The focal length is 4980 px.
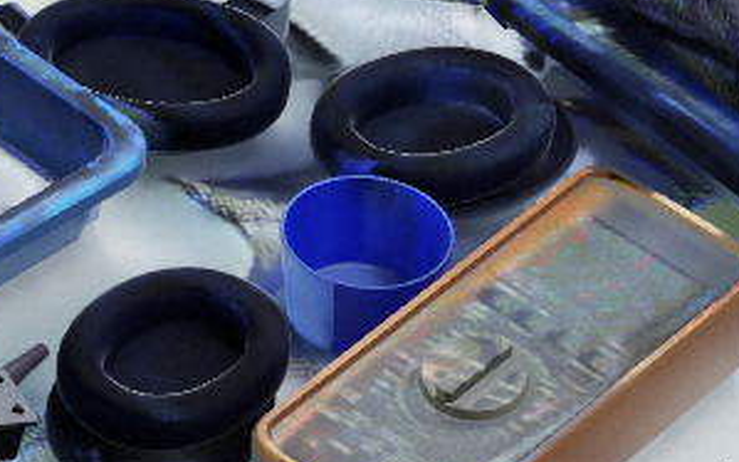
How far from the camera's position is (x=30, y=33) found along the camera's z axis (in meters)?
1.949

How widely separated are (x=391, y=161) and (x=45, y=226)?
14.4 cm

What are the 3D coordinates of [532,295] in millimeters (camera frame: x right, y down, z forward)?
(60, 24, 1835)

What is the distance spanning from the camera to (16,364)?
182.6cm

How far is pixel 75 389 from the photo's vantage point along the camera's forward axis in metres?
1.790

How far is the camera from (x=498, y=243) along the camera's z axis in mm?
1852

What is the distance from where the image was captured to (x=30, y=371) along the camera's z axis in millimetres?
1831

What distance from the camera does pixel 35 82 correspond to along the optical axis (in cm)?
190.3

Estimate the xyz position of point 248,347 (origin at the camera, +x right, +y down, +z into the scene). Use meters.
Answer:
(-0.044, 0.042, 1.815)

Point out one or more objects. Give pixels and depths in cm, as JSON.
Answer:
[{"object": "orange multimeter", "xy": [488, 344], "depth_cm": 180.3}]

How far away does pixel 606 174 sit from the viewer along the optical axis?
188.2cm

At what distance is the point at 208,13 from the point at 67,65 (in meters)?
0.060

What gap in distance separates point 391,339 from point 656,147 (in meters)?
0.213

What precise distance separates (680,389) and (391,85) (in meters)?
0.194

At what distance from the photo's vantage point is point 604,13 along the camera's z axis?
204.9 centimetres
